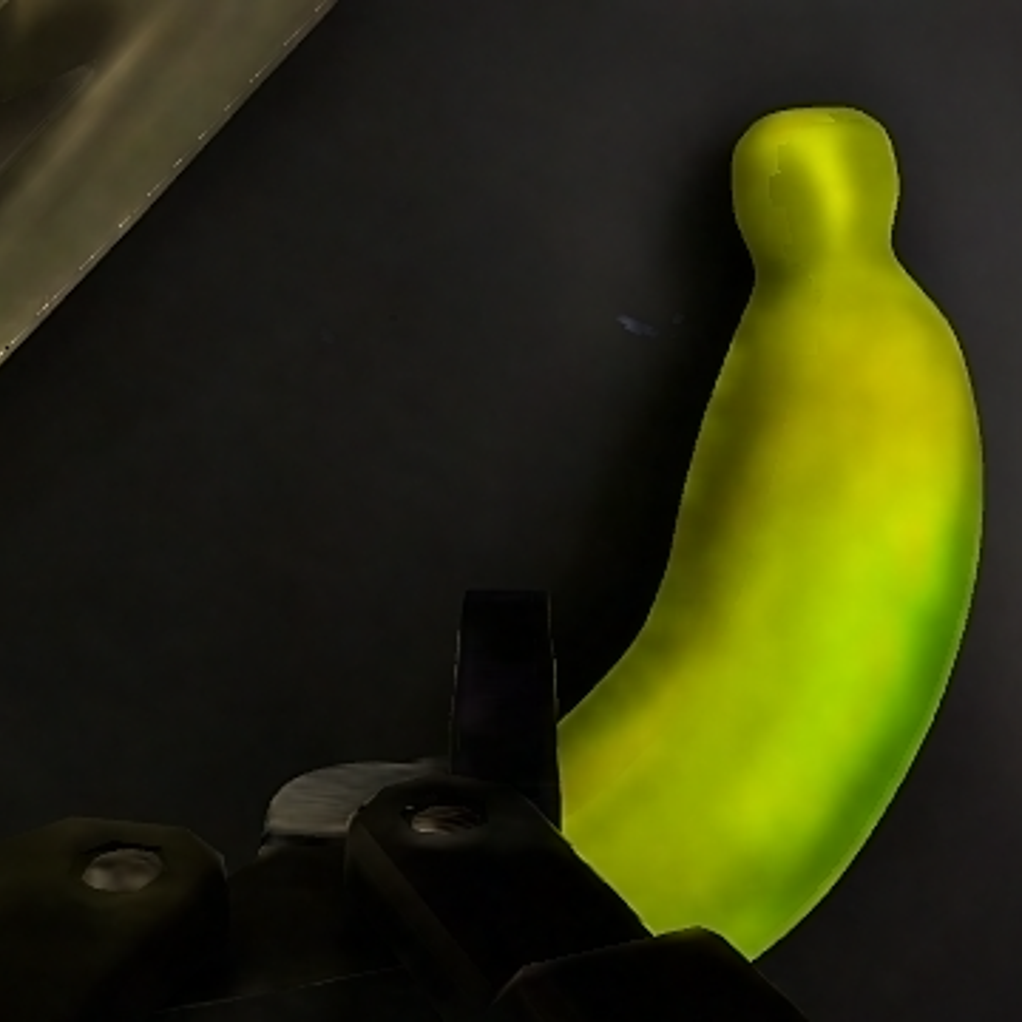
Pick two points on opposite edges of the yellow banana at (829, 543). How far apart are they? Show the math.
Real size ~ 2.7 cm
Edge pixels: (681, 498), (973, 588)
Size in the image = sqrt((973 - 681)**2 + (588 - 498)**2) = 306 px
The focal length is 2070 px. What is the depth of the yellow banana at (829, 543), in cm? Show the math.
Distance = focal length * real size / size in the image = 2070 * 2.7 / 306 = 18.3 cm
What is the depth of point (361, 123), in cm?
20.2
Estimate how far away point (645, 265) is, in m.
0.205
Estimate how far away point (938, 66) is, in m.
0.204
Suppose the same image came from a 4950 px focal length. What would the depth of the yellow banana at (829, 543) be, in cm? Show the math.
Distance = focal length * real size / size in the image = 4950 * 2.7 / 306 = 43.7 cm
